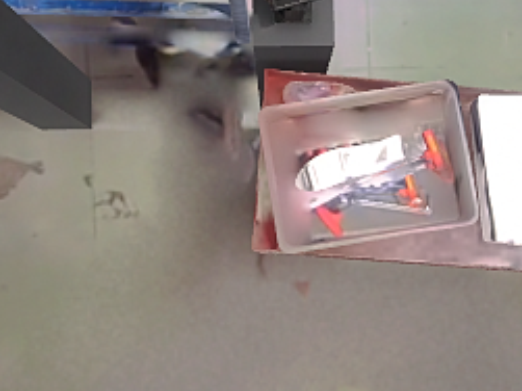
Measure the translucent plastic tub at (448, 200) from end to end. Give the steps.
Actual size ≈ 37.5 cm
Opposite edges: (268, 181), (467, 149)
Size in the image = sqrt((467 - 268)^2 + (181 - 149)^2) = 202 px
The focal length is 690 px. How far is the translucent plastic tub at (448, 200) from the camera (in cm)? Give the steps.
Distance from the camera = focal length * actual size / size in the image = 690 * 37.5 / 202 = 128.1 cm
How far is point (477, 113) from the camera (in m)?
1.302
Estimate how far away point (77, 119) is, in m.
1.821
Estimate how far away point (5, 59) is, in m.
1.334
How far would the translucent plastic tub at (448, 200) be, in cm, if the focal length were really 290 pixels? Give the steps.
Distance from the camera = focal length * actual size / size in the image = 290 * 37.5 / 202 = 53.8 cm
